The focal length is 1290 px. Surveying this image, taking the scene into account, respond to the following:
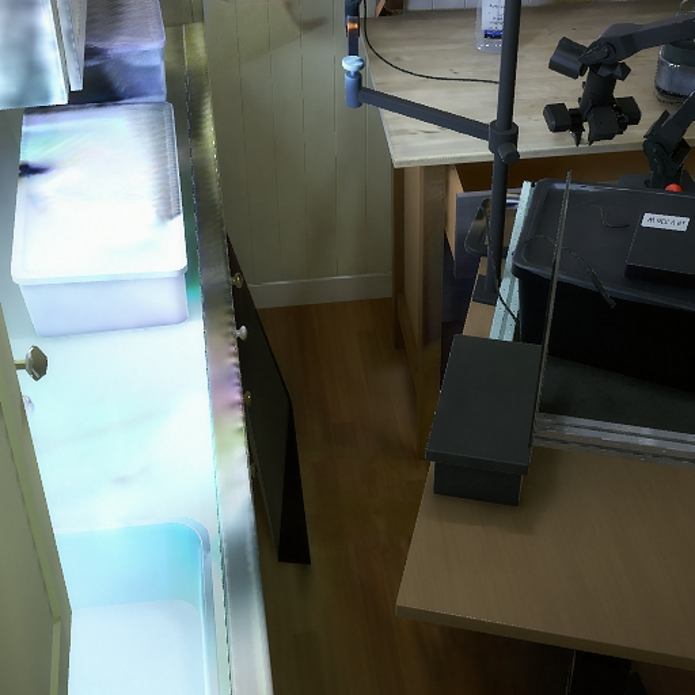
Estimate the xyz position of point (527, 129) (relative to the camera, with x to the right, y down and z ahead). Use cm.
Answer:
(38.7, -46.9, 278.5)

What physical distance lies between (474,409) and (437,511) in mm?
163

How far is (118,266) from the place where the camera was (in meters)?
2.225

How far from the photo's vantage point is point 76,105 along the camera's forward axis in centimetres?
261.9

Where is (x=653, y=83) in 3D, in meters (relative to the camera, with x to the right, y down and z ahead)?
(0.695, -0.599, 2.936)

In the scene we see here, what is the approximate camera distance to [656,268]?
2042 millimetres

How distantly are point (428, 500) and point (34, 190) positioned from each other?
3.184 feet

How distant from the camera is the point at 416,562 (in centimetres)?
186.8

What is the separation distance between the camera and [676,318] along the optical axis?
2.018 meters

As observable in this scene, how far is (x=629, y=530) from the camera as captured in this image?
191.2cm

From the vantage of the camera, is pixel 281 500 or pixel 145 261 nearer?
pixel 145 261

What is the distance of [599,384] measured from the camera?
2160mm

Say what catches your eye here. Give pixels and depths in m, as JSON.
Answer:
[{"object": "storage box", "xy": [73, 302], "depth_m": 2.239}]

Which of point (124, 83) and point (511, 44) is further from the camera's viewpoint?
point (124, 83)

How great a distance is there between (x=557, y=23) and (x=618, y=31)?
792 millimetres

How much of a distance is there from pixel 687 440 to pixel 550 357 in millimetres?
304

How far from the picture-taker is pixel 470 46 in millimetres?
3076

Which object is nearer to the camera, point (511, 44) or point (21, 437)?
point (21, 437)
